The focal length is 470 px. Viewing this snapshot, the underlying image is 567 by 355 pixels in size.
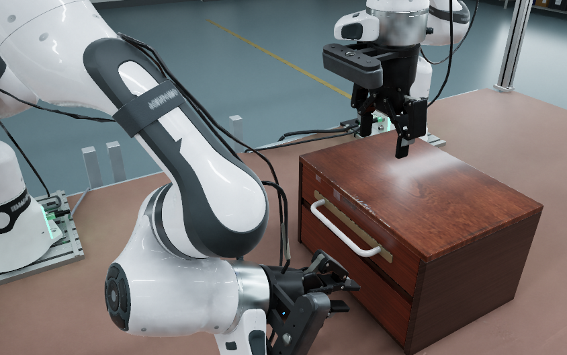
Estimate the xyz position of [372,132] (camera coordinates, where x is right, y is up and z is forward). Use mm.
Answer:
(269, 137, 1432)

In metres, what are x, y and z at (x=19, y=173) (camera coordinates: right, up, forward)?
(-0.496, 0.007, 0.896)

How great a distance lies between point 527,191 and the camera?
3.927 ft

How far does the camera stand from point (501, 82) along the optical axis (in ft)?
5.903

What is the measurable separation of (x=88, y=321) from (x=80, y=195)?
0.437 m

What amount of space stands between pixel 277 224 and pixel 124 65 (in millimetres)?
668

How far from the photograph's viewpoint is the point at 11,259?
0.914 m

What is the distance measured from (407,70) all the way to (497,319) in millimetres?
475

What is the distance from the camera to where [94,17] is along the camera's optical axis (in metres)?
0.495

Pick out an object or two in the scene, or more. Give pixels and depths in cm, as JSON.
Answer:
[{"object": "brown wooden drawer box", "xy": [479, 229], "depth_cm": 71.6}]

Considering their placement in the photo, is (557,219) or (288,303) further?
(557,219)

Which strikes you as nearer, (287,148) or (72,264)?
(72,264)

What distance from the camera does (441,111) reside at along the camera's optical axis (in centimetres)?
164.4

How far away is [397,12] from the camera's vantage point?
635 millimetres

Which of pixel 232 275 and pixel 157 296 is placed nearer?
pixel 157 296

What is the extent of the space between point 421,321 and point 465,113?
1072mm

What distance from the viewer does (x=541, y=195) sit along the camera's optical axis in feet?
3.874

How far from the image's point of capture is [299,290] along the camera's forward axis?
2.032 feet
